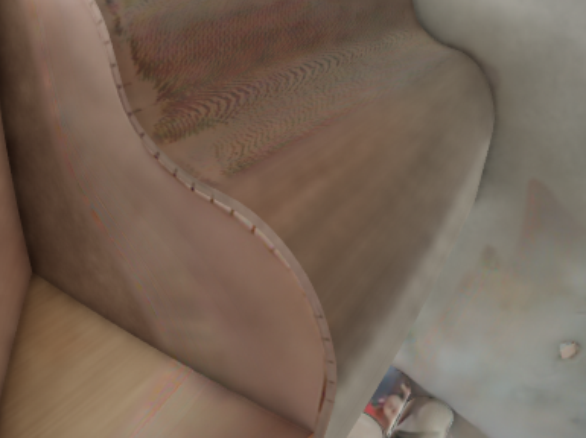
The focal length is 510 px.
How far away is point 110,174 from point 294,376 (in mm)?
232

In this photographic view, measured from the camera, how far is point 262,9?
1.711ft

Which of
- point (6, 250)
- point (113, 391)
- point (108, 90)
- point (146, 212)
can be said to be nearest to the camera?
point (108, 90)

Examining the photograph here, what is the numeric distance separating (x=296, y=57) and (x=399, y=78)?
0.196 metres

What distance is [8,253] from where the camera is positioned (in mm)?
485

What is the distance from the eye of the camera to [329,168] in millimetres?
435

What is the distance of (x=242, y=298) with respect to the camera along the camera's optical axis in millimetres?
395

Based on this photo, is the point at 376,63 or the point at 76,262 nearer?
the point at 76,262

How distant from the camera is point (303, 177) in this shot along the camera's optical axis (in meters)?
0.408

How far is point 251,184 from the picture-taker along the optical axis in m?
0.376

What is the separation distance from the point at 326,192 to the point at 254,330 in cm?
12.6

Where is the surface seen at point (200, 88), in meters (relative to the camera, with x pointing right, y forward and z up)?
(-0.082, 0.435, 0.116)

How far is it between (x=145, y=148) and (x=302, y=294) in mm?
164

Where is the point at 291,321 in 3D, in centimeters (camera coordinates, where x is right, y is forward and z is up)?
(-0.1, 37.8, -7.8)

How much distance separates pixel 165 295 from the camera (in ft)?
1.465

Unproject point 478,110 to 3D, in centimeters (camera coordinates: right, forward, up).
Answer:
(33.7, 85.7, 19.1)

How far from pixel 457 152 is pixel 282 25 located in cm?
31.1

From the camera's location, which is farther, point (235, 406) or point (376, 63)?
point (376, 63)

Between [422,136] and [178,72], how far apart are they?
0.312m

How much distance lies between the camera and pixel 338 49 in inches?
26.22

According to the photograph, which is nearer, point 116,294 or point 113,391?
point 113,391

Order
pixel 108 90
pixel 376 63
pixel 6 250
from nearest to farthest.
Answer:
pixel 108 90 → pixel 6 250 → pixel 376 63

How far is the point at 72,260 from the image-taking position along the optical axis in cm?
51.1
